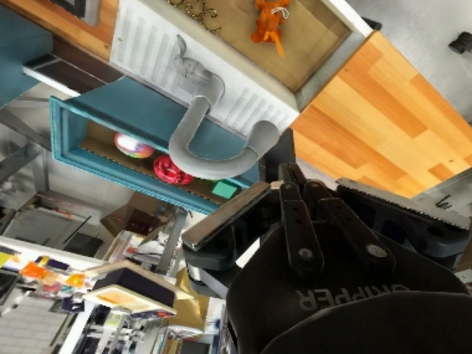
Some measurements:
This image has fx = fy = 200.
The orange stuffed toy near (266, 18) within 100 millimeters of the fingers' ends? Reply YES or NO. NO
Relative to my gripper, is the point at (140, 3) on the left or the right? left
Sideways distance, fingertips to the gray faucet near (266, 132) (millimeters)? left 12 millimeters
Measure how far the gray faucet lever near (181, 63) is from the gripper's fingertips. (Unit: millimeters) approximately 237 millimeters
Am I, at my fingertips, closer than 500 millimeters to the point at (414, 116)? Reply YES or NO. YES
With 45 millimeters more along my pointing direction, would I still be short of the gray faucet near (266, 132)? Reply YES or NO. YES
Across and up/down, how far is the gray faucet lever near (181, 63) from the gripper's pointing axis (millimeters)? left 130 millimeters and up 95 millimeters
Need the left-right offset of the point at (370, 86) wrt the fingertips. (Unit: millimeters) right 176 millimeters
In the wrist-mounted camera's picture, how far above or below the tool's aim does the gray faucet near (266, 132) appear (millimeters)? up 16 millimeters
